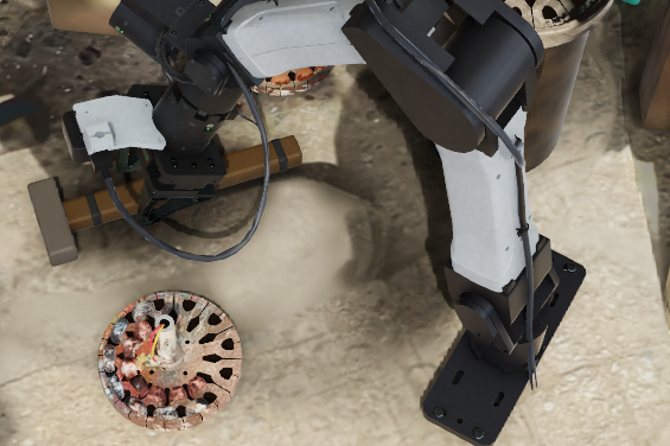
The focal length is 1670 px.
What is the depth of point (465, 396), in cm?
146.0
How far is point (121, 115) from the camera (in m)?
1.445
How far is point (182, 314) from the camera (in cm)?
150.1
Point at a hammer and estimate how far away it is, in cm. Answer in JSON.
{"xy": [61, 241], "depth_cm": 152.2}
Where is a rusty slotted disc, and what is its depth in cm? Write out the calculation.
Pixel: (172, 370)
Endpoints: (97, 361), (241, 361)
Size in pixels = 241 - 97 = 144 px
Real size ≈ 12.7 cm
Distance from the camera = focal length × real size / size in pixels = 1670 × 12.7 / 144 = 147.3 cm
